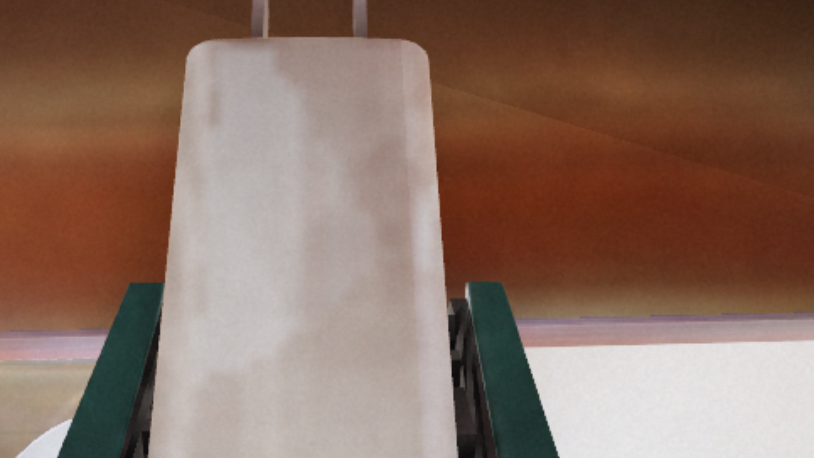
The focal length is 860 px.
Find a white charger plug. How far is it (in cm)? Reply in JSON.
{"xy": [327, 442], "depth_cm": 7.4}
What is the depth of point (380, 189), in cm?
8.7
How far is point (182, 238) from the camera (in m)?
0.084
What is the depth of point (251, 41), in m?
0.095
